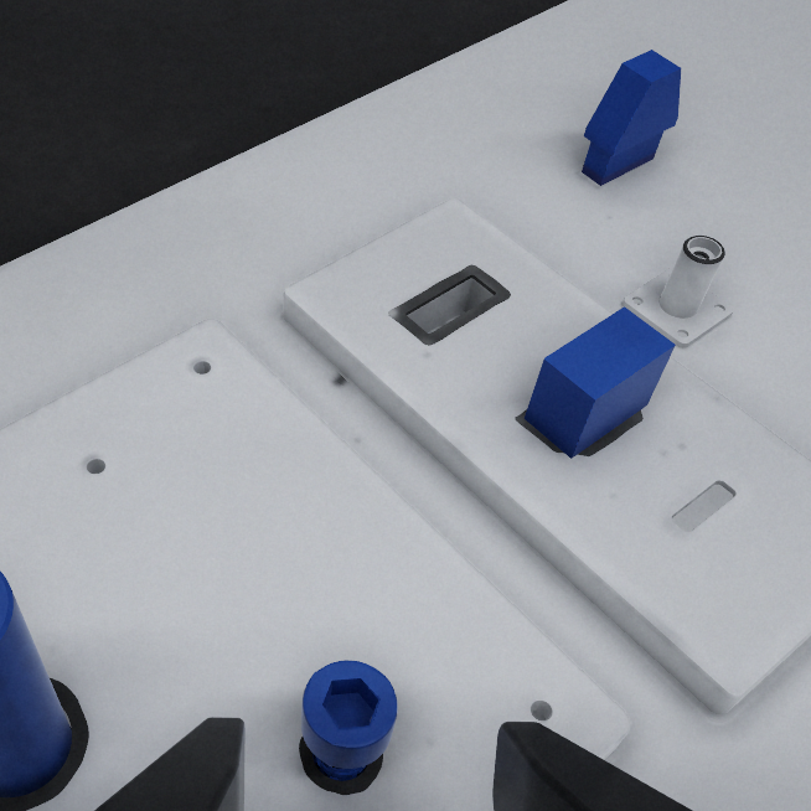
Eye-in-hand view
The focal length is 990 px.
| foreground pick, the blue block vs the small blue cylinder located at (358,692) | the small blue cylinder |
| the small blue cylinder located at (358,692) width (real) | 13 millimetres |
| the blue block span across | 27 millimetres |
